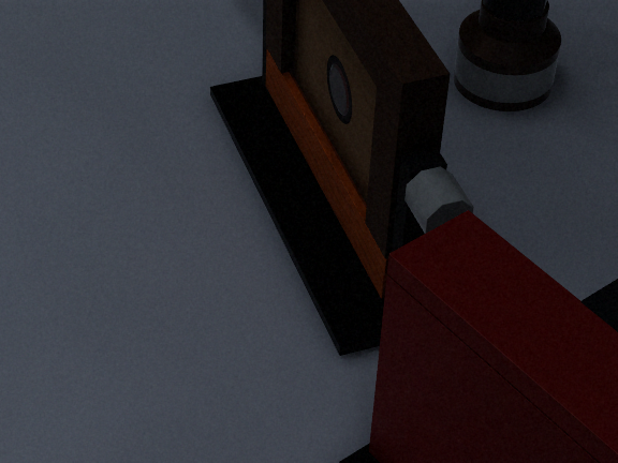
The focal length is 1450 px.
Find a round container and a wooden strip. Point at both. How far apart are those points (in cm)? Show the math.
Round container: at (506, 74), depth ≈ 73.3 cm
Wooden strip: at (297, 113), depth ≈ 70.3 cm
Offset in the image plane ≈ 11.0 cm
Depth offset = 73.3 - 70.3 = 3.0 cm
Distance = sqrt(offset in the image plane^2 + depth offset^2) = sqrt(11.0^2 + 3.0^2) = 11.4 cm
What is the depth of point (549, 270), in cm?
66.9
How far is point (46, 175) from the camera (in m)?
0.72
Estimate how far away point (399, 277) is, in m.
0.51
